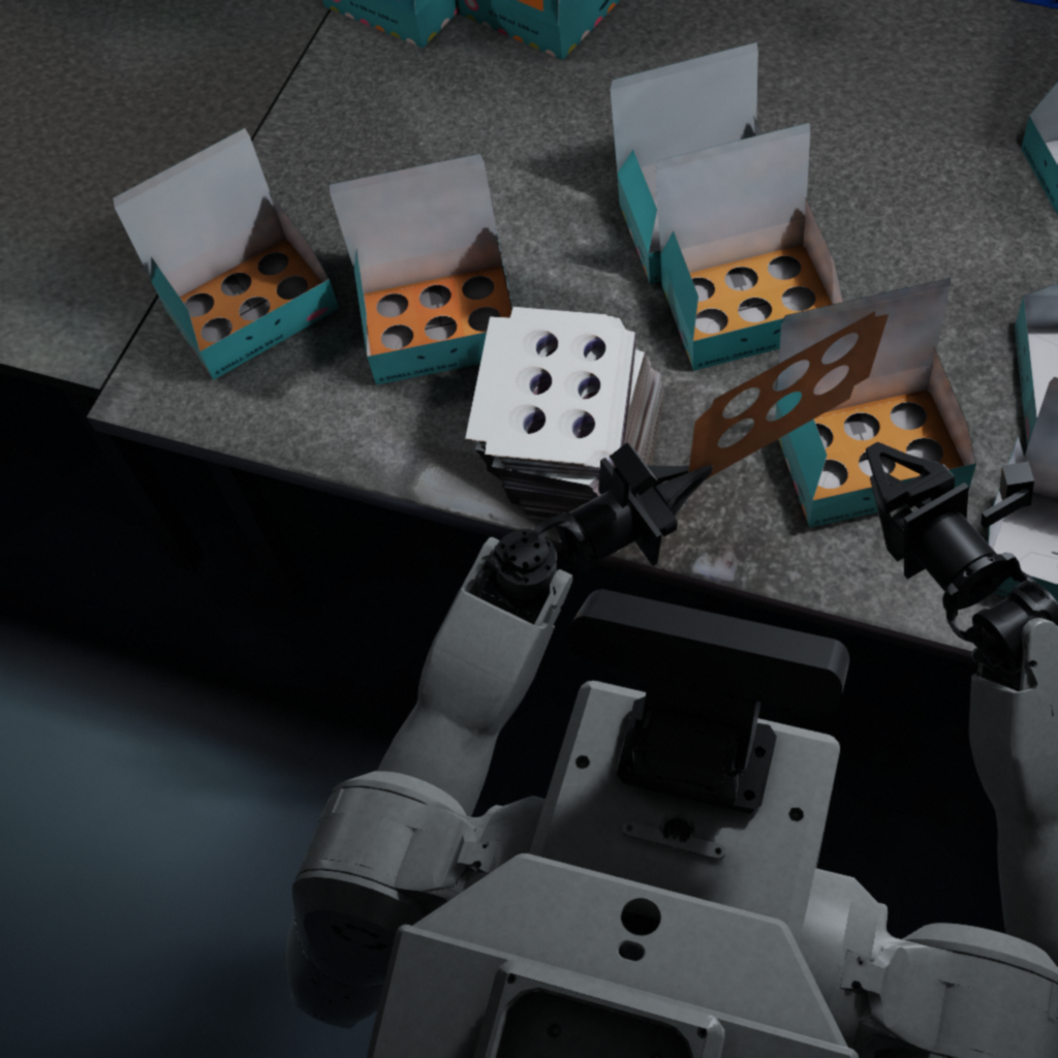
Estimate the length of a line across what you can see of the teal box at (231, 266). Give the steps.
Real span ≈ 26.3 cm
Edge pixels: (175, 164), (275, 345)
Span in the image = sqrt((275 - 175)^2 + (345 - 164)^2) = 207 px
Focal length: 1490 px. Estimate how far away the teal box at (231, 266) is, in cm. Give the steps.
Distance from the camera = focal length * real span / span in the image = 1490 * 26.3 / 207 = 189.3 cm
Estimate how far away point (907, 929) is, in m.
2.139
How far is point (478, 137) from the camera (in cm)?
214.8
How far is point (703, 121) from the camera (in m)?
1.962
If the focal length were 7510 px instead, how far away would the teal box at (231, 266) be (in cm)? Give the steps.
Distance from the camera = focal length * real span / span in the image = 7510 * 26.3 / 207 = 954.2 cm
